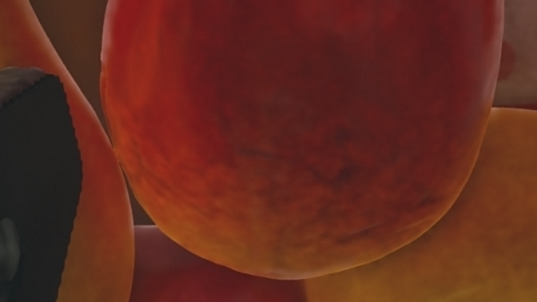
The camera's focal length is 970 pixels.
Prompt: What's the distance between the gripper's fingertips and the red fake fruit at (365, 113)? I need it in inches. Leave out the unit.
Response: 1

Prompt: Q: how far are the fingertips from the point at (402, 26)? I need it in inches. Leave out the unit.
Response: 1

